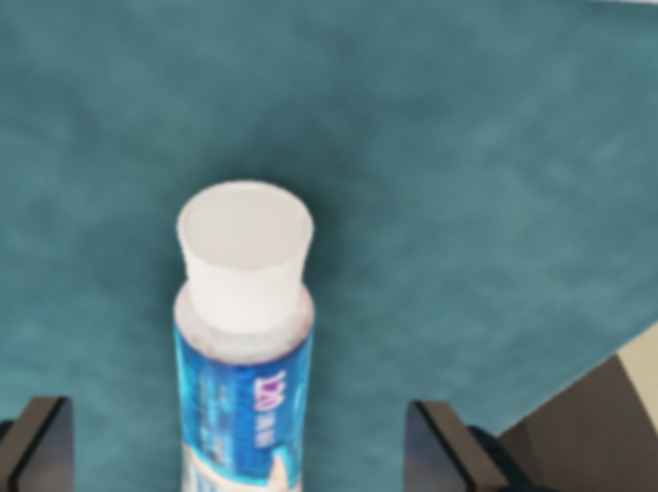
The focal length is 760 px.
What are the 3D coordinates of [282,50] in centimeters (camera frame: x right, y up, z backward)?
(-1.1, 4.3, -16.7)

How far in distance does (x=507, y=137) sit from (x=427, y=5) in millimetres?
41

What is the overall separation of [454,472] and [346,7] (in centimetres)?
9.6

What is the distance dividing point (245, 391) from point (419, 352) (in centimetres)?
6.9

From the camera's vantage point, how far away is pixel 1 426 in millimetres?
134

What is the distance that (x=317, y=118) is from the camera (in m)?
0.179

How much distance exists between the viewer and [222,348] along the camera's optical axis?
17.9 cm

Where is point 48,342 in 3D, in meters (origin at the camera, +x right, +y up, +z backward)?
(-0.085, -0.029, -0.220)

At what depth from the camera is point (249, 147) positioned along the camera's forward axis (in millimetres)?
182

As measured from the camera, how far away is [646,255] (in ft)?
0.715

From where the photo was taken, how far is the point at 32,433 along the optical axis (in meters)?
0.123

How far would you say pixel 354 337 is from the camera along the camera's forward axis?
0.754ft

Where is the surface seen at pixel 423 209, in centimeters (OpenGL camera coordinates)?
(2.3, 0.9, -20.0)

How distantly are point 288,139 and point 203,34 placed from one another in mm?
33

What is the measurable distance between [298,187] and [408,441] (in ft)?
0.231

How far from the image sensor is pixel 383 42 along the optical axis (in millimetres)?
168

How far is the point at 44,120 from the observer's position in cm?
17.1

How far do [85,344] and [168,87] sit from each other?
3.62 inches
